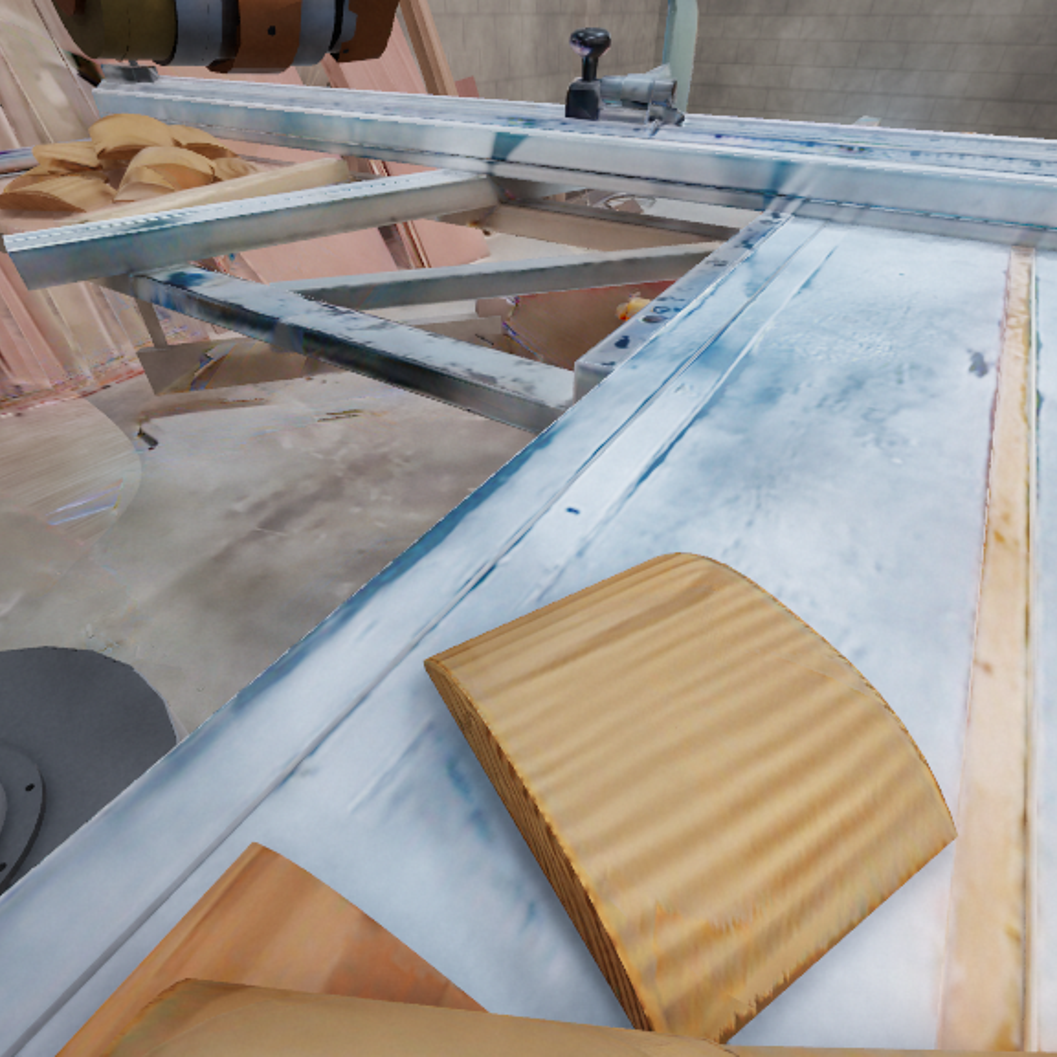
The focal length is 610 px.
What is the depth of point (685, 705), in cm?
16.3
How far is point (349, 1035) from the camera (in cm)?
8.8
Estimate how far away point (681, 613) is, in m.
0.189
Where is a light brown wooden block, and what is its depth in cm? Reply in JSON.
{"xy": [751, 795], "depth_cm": 14.8}
